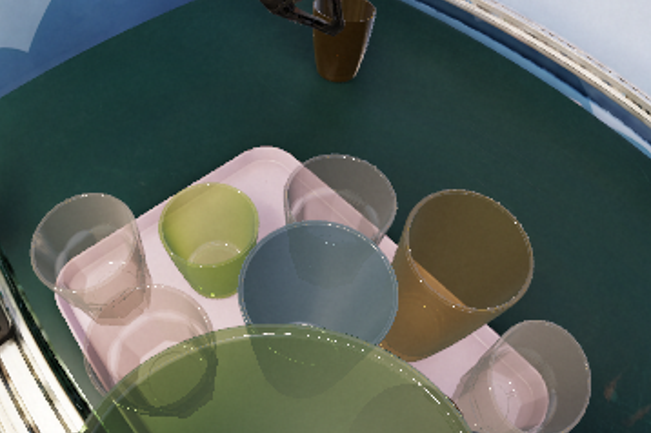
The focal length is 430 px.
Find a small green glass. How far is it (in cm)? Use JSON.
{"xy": [202, 228], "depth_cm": 36.3}
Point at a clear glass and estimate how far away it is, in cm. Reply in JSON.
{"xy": [91, 251], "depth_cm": 34.0}
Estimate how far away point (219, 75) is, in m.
0.548
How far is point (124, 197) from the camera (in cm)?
41.9
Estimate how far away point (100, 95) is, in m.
0.521
